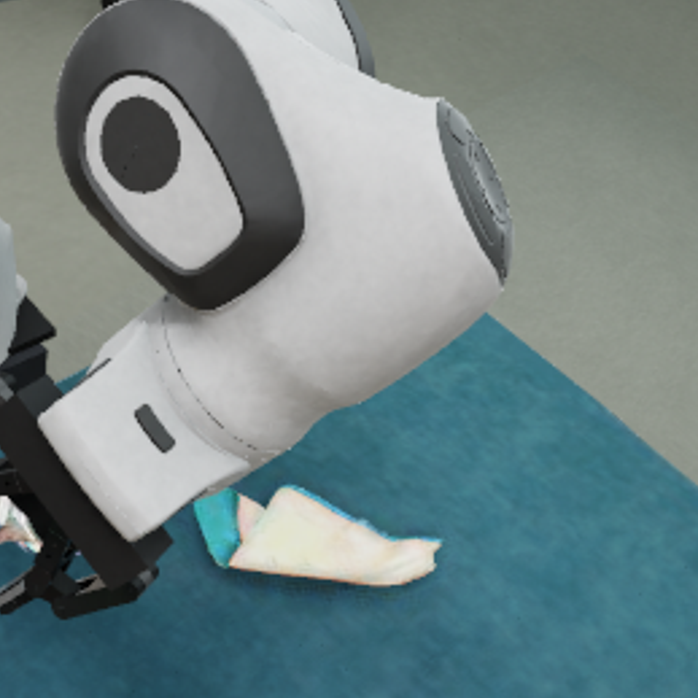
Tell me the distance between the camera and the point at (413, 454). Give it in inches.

The depth is 33.8 in.

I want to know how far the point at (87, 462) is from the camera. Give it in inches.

Close to 14.5 in.

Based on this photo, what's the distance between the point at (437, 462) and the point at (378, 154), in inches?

Just about 20.8 in.

